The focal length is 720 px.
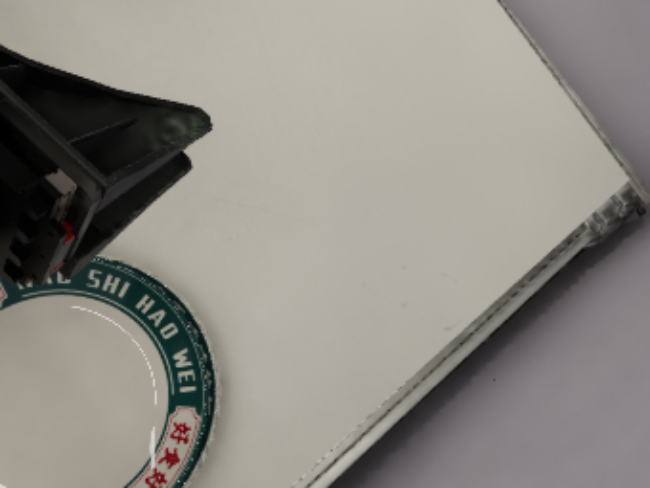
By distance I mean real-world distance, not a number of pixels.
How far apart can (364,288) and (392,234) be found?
0.054m

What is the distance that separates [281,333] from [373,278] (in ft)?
0.299

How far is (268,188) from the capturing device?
59.3 centimetres

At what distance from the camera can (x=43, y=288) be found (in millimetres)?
512

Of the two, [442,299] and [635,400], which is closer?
[635,400]

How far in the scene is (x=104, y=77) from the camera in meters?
0.576

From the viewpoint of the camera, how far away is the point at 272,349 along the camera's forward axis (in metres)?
0.569

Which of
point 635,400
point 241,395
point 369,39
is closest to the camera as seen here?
point 635,400

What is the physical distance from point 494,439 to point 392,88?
31.5cm

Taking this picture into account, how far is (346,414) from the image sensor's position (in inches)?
22.62

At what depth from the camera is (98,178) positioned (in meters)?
0.271

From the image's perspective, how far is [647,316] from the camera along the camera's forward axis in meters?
0.503

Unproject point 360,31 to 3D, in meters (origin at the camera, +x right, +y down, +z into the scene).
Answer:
(0.032, -0.191, 0.642)

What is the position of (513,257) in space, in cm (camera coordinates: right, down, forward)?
(17.0, 1.2, 63.9)

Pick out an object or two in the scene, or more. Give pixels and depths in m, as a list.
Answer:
- white round plate [100, 364]: 0.519 m

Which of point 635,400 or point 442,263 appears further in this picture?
point 442,263

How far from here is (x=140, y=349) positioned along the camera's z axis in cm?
52.8

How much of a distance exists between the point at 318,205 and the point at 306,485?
0.226 m
